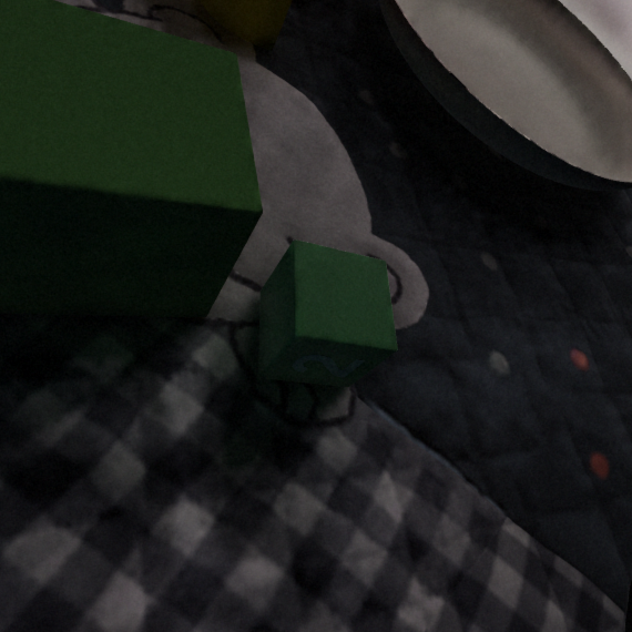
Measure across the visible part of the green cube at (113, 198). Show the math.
Real span ≈ 6.8 cm
Opposite edges: (95, 314), (140, 25)
Span in pixels = √((140 − 95)² + (314 − 25)²) = 292 px
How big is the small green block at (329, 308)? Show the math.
Real span ≈ 3.9 cm
Opposite edges: (322, 384), (336, 249)
Span in pixels = √((336 − 322)² + (384 − 249)²) = 136 px
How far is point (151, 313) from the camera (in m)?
0.132
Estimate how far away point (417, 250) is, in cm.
19.7
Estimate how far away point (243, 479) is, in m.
0.125
